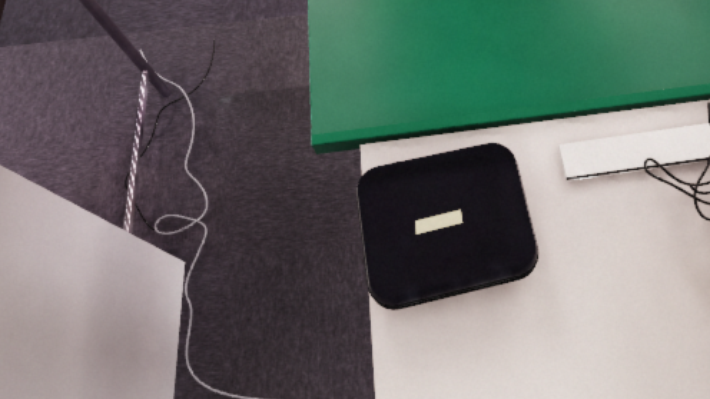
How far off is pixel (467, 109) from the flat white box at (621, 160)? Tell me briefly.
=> Looks like 29.7 cm.
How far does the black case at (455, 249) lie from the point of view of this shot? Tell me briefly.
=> 75.5 cm or so.
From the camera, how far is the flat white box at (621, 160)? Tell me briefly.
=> That's 83.6 cm.
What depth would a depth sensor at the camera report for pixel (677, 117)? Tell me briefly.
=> Somewhere near 85.8 cm.
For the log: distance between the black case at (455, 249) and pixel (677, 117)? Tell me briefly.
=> My estimate is 50.9 cm.
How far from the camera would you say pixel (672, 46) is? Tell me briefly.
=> Somewhere near 90.2 cm.
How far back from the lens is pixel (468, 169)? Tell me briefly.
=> That's 80.3 cm.
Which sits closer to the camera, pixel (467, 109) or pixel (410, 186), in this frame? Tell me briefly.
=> Looks like pixel (410, 186).
